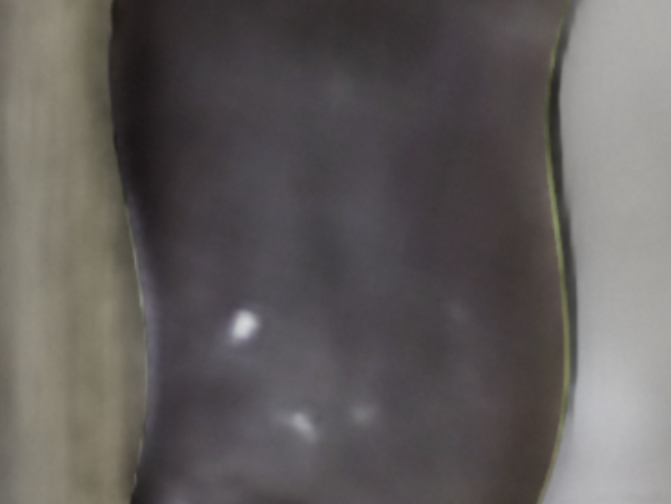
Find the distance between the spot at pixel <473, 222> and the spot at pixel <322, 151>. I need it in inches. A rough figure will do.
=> 1
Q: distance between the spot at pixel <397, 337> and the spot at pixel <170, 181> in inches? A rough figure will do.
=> 2
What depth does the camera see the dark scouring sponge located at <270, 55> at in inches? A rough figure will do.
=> 8
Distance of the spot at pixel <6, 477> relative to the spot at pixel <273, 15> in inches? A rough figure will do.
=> 3
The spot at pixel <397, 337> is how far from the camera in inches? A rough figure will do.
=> 8
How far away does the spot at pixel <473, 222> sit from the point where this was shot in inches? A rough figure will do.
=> 8
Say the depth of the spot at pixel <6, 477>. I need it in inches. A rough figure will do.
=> 9
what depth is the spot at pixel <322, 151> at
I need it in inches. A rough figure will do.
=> 8
